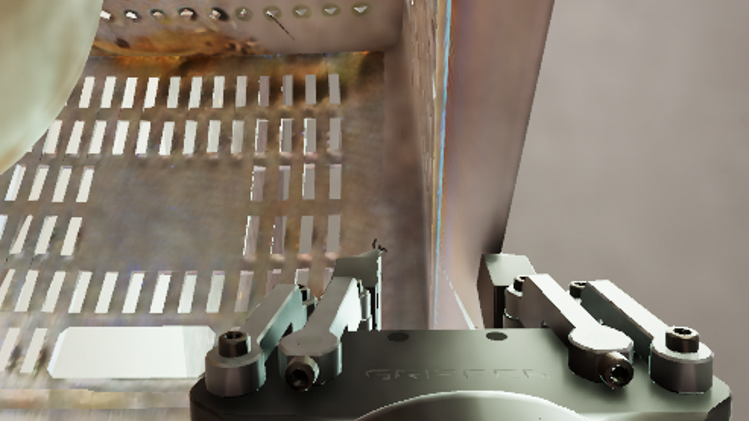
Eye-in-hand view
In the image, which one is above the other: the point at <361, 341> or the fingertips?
the fingertips
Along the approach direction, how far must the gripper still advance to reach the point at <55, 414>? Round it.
roughly 0.11 metres
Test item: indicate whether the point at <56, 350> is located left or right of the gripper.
left
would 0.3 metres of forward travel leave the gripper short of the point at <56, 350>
no
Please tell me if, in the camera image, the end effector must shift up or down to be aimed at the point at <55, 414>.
down
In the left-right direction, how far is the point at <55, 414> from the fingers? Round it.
left 0.19 metres
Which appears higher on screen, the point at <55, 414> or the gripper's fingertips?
the gripper's fingertips
